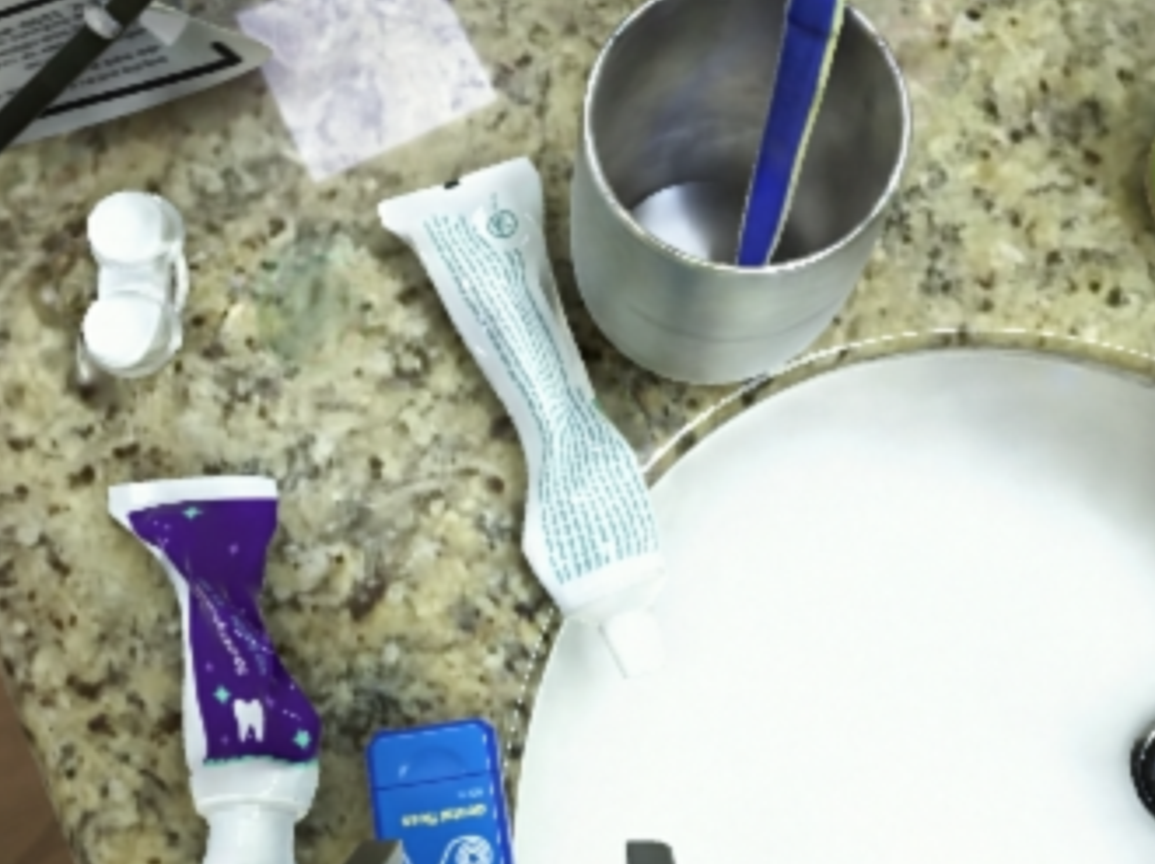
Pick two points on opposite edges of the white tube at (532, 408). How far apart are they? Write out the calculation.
Physical span ≈ 14.7 cm
Endpoints: (454, 182), (605, 618)
Span in pixels = √((605 - 454)² + (618 - 182)²) = 461 px
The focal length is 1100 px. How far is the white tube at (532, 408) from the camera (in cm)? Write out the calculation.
Depth = focal length × physical span / span in pixels = 1100 × 14.7 / 461 = 35.1 cm
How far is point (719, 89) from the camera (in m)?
0.33
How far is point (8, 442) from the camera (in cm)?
36.5
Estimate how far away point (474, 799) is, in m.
0.33
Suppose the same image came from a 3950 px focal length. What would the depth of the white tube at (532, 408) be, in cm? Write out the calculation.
Depth = focal length × physical span / span in pixels = 3950 × 14.7 / 461 = 126.0 cm
